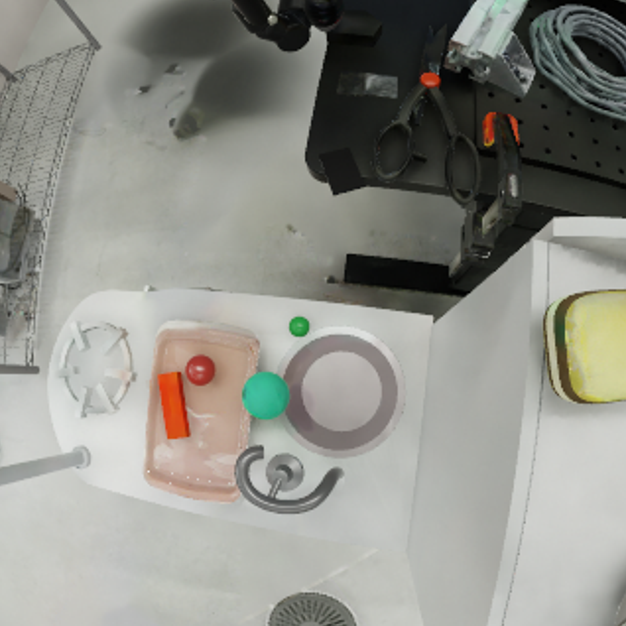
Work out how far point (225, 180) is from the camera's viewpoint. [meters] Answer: 1.166
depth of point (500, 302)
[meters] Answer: 0.248
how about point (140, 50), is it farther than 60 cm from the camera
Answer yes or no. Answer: yes
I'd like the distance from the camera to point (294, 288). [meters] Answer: 1.089
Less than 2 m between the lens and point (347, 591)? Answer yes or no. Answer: yes
